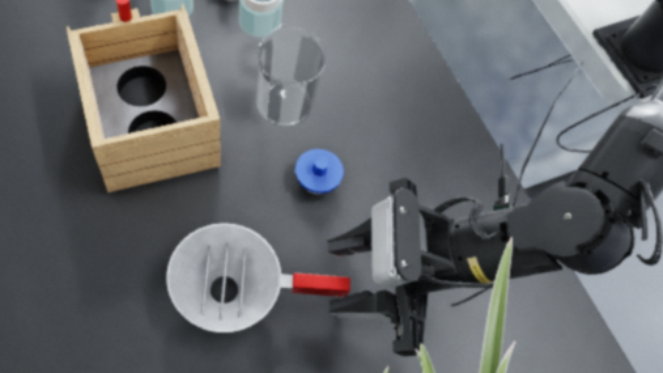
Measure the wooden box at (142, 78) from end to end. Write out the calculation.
Actual span ≈ 17.9 cm
Opposite edges: (129, 21), (166, 179)
Span in the image = √((166 − 129)² + (179 − 21)²) = 162 px
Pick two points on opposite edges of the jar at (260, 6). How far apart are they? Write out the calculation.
Actual span ≈ 5.3 cm
Opposite edges: (239, 6), (282, 6)
Span in the image = 282 − 239 = 43 px
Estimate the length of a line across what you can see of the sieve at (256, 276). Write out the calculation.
Actual span ≈ 9.5 cm
Opposite edges: (239, 225), (268, 312)
Span in the image = √((268 − 239)² + (312 − 225)²) = 92 px
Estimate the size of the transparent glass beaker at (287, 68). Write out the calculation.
Actual span ≈ 11.3 cm
Opposite edges: (271, 122), (300, 27)
Span in the image = √((300 − 271)² + (122 − 27)²) = 99 px
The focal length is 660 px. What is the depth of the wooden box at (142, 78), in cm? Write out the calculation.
Depth = focal length × actual span / span in the image = 660 × 17.9 / 162 = 72.9 cm
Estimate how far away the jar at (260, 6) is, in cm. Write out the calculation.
Depth = focal length × actual span / span in the image = 660 × 5.3 / 43 = 81.3 cm
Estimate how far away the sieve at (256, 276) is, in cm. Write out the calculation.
Depth = focal length × actual span / span in the image = 660 × 9.5 / 92 = 68.2 cm
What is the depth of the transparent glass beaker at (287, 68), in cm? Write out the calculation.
Depth = focal length × actual span / span in the image = 660 × 11.3 / 99 = 75.3 cm
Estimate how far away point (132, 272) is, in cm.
70.8
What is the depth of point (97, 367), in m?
0.666
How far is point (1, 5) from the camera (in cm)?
85.0
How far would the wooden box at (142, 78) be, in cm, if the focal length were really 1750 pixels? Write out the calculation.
Depth = focal length × actual span / span in the image = 1750 × 17.9 / 162 = 193.4 cm
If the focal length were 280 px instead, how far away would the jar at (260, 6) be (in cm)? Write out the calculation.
Depth = focal length × actual span / span in the image = 280 × 5.3 / 43 = 34.5 cm
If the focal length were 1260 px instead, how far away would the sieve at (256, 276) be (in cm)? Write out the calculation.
Depth = focal length × actual span / span in the image = 1260 × 9.5 / 92 = 130.1 cm
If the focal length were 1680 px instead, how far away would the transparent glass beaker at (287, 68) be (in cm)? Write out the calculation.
Depth = focal length × actual span / span in the image = 1680 × 11.3 / 99 = 191.8 cm
